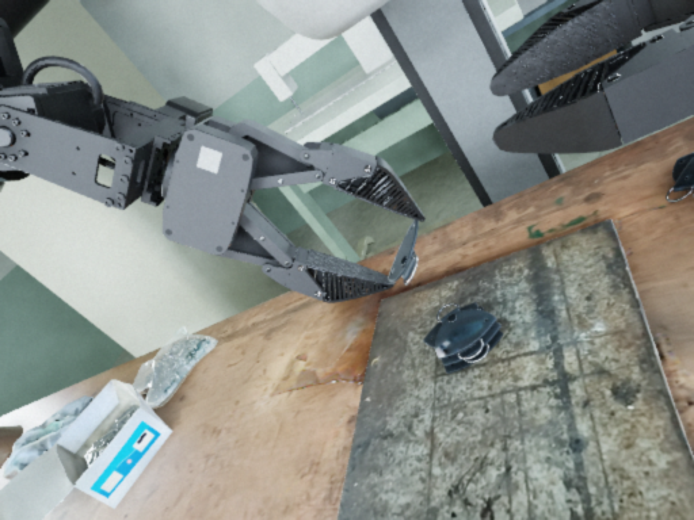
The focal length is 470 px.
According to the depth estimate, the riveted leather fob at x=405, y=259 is 32.7 cm from the camera.
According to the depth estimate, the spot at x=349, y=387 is 45.1 cm from the camera.
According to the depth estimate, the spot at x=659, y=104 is 18.2 cm from the camera.
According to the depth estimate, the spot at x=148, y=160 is 30.7 cm from the camera.
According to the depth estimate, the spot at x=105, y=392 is 66.1 cm from the camera.
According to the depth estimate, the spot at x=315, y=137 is 149.1 cm from the camera.
